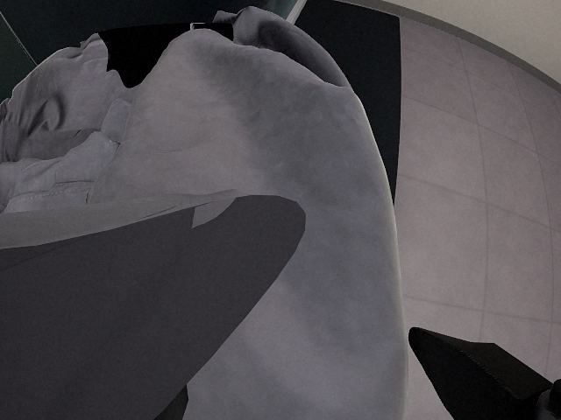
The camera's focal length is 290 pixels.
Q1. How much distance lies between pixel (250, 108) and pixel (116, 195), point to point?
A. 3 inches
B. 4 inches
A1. A. 3 inches

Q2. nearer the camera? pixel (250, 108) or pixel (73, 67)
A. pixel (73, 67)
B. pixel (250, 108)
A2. B. pixel (250, 108)

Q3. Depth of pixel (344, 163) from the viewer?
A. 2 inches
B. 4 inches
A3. B. 4 inches

